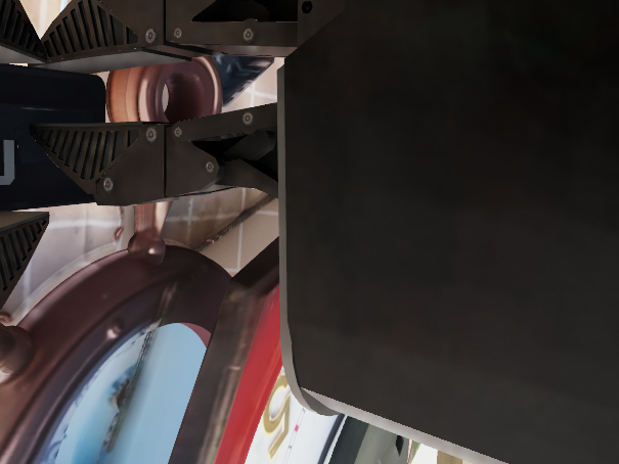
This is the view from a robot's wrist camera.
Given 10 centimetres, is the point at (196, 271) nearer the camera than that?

no

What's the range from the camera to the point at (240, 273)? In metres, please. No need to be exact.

approximately 0.24 metres

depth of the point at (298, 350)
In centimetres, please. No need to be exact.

approximately 3 centimetres

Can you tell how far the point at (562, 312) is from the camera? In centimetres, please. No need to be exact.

approximately 2 centimetres

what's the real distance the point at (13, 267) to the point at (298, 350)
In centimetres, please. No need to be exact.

approximately 16 centimetres

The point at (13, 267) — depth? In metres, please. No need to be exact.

approximately 0.16 metres

